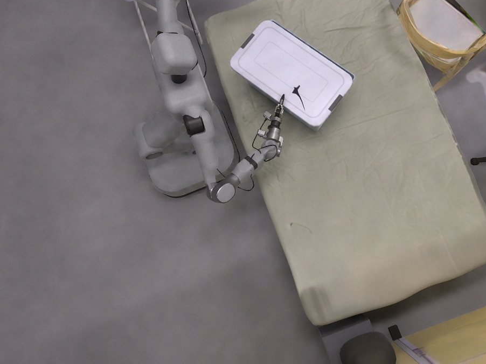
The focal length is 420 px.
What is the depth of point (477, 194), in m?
2.423
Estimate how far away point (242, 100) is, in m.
2.585
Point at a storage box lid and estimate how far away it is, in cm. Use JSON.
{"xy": [318, 87], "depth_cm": 219.5}
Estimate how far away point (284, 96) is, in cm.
218.9
